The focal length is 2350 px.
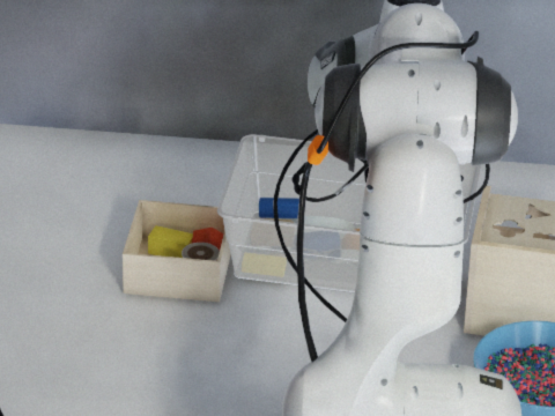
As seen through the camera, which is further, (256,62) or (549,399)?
(256,62)

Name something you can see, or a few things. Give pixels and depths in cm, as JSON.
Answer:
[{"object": "wooden shape sorter cube", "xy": [498, 276], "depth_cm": 301.4}, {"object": "blue bowl", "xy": [494, 341], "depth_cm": 296.9}]

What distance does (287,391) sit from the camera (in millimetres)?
2530

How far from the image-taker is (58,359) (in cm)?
300.3

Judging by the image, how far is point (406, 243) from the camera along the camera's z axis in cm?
245.5

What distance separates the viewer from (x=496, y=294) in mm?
3030

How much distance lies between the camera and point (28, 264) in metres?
3.175

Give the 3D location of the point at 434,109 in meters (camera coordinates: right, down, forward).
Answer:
(0.167, -0.106, 2.517)

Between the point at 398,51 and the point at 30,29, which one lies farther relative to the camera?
the point at 30,29

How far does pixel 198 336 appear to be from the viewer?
3.051 metres

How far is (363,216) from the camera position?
8.174 ft

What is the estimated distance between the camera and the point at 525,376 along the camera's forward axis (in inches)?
115.47

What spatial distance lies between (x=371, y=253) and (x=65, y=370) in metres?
0.647

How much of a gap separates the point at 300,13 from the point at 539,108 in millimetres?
370

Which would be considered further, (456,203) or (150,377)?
(150,377)

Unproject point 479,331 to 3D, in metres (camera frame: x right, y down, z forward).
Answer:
(0.263, 0.160, 3.067)

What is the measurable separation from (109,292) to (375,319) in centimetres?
72.5

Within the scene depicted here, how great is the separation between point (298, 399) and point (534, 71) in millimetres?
982
